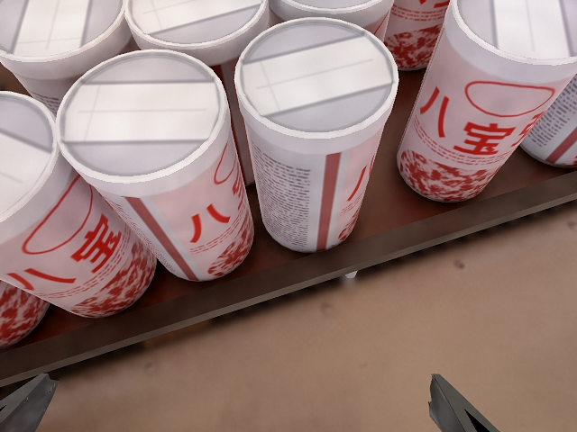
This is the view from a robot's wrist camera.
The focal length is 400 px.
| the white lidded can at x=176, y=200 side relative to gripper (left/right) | left |
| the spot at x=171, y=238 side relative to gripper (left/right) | left |
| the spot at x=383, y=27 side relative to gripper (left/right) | right |
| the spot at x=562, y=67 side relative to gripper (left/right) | right |
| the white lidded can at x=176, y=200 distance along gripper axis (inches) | 3 |
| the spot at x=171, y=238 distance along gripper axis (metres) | 0.10 |
